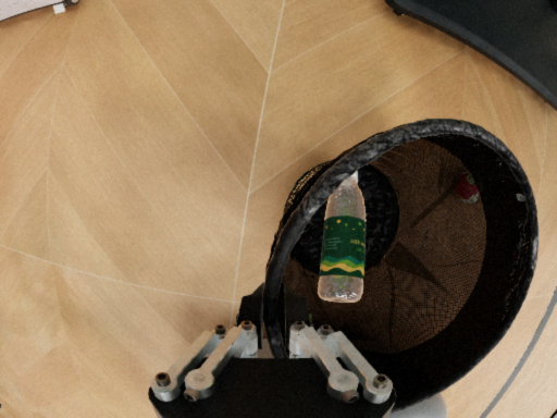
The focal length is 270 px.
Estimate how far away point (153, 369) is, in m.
0.486
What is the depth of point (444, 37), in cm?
40.4
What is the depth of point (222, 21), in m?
0.363
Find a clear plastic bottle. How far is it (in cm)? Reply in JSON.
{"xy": [344, 269], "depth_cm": 29.0}
